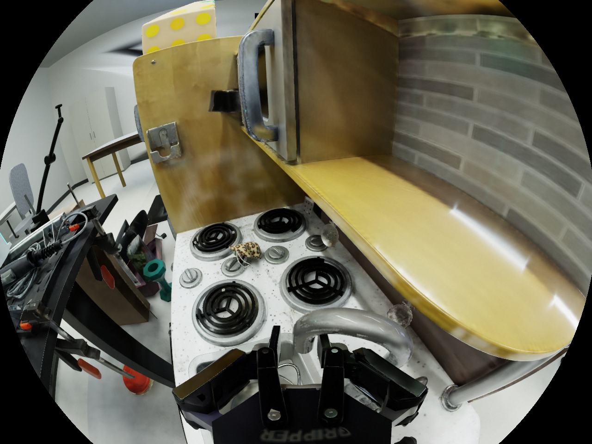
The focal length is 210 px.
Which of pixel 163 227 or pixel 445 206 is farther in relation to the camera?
pixel 163 227

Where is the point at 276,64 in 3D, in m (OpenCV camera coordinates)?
(-0.017, -0.139, 0.145)

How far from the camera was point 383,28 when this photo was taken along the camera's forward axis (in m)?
0.13

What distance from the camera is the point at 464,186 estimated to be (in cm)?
14.4

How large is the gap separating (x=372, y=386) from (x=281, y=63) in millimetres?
245

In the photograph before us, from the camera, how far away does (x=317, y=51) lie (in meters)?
0.14

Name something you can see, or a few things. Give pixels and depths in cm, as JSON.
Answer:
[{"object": "microwave door", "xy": [272, 124], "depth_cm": 20.0}, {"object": "faucet", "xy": [353, 319], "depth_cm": 11.5}]

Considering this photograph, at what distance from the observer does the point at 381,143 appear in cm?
21.2

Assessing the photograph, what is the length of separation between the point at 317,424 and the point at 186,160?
1.640ft

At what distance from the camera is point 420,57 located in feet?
0.43

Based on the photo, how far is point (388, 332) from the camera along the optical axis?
10.8 centimetres

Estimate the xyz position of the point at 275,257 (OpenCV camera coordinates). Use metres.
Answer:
(-0.042, 0.073, 0.416)

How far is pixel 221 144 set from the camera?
0.43 metres

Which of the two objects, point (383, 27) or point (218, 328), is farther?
point (218, 328)

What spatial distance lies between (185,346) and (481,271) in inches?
14.85

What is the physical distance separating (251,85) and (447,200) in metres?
0.19

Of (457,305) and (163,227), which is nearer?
(457,305)

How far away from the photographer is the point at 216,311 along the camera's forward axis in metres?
0.31
